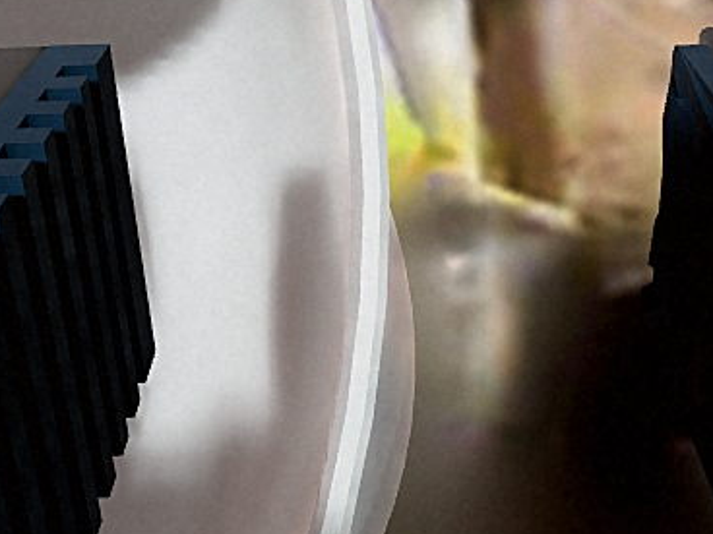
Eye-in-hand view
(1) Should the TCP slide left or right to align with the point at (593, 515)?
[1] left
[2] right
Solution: 2
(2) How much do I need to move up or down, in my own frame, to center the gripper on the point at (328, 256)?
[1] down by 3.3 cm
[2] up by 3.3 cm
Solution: 1
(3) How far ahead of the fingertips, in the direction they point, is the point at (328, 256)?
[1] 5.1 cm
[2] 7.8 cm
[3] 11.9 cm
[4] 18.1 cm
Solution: 1
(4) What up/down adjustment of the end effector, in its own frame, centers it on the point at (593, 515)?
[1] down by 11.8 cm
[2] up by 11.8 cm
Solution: 1
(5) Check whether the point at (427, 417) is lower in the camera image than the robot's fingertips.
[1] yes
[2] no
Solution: 1
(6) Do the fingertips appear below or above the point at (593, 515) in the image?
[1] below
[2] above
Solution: 2
